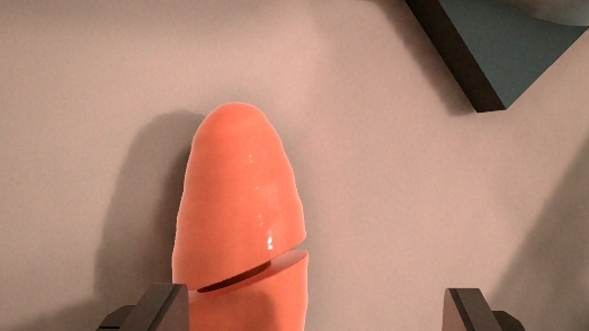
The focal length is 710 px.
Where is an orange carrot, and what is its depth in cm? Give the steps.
Pixel: (241, 209)
Opposite edges: (172, 255), (308, 255)
Apparent size = 308 - 172 = 136 px
Actual size ≈ 3.6 cm
Depth = focal length * actual size / apparent size = 710 * 3.6 / 136 = 18.8 cm
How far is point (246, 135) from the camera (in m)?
0.187
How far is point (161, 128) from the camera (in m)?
0.207
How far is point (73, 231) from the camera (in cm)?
19.6
